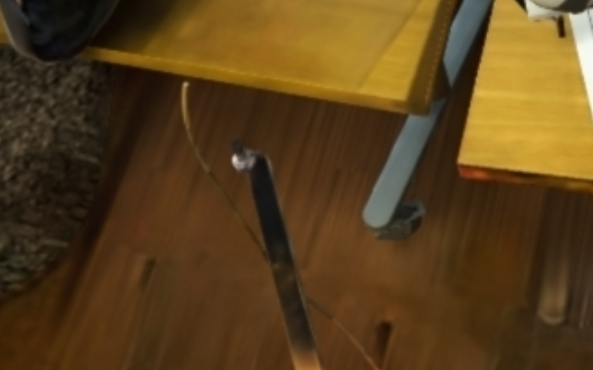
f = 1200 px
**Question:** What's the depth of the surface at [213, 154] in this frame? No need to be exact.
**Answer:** 227 centimetres

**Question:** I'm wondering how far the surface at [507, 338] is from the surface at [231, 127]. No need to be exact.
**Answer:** 67 centimetres

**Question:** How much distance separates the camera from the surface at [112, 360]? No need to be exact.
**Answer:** 212 centimetres

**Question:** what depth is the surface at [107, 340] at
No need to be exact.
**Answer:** 214 centimetres

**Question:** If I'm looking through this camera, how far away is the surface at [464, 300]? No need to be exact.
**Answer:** 201 centimetres

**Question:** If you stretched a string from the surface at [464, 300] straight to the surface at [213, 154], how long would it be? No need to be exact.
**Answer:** 56 centimetres

